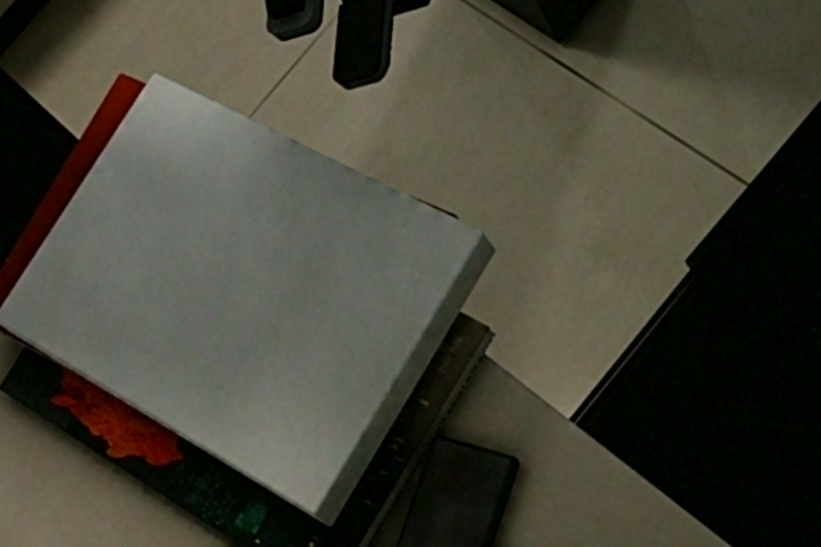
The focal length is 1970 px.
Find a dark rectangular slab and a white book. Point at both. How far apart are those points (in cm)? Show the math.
Dark rectangular slab: at (459, 518), depth ≈ 87.4 cm
White book: at (206, 270), depth ≈ 92.0 cm
Gap in the image plane ≈ 15.5 cm
Depth gap = 92.0 − 87.4 = 4.6 cm
Distance = √(gap in the image plane² + depth gap²) = √(15.5² + 4.6²) = 16.2 cm
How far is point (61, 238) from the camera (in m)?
0.958
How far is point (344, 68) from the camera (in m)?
0.784
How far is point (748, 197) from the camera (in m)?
1.182
